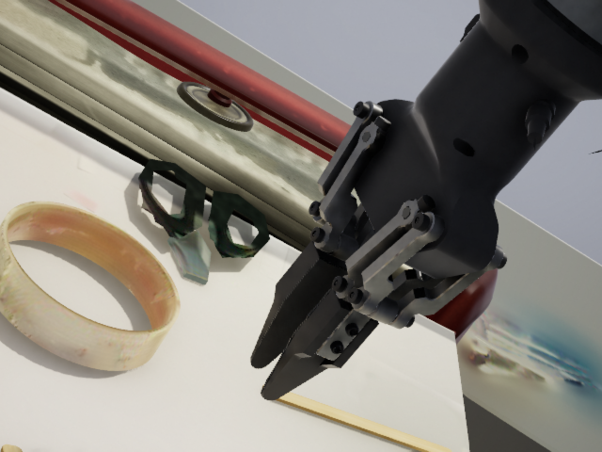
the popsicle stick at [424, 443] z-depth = 30.3 in
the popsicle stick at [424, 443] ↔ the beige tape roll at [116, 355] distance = 7.2 in
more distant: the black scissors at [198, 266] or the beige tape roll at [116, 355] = The black scissors
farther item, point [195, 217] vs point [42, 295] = Point [195, 217]
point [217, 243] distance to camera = 31.7 in
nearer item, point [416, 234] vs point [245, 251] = Point [416, 234]
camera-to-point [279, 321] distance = 25.1 in
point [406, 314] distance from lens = 23.4 in
